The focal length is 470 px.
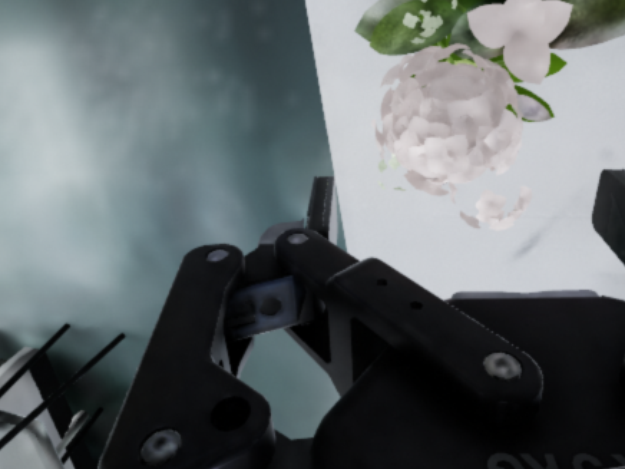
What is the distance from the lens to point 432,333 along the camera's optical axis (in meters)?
0.080

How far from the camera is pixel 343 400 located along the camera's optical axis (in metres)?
0.081

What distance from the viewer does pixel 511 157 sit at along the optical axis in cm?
21.1

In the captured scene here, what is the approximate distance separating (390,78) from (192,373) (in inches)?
7.05

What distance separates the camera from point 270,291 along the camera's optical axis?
4.48 inches

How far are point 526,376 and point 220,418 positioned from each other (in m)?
0.047

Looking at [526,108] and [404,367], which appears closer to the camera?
[404,367]

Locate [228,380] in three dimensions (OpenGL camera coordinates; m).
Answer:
(-0.013, -0.023, -0.081)

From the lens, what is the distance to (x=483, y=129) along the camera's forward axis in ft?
0.639

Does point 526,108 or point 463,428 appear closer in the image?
point 463,428

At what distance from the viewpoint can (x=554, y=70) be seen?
0.870 feet

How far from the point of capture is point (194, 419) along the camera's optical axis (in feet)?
0.249

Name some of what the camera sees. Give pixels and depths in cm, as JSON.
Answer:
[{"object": "pink artificial flowers", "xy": [445, 141], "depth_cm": 19.6}]

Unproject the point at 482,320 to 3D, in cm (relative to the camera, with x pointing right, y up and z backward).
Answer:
(3.3, -1.6, -9.1)

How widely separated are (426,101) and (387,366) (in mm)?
148

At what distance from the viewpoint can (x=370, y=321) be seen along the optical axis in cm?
9.0

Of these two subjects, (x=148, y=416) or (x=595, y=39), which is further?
(x=595, y=39)
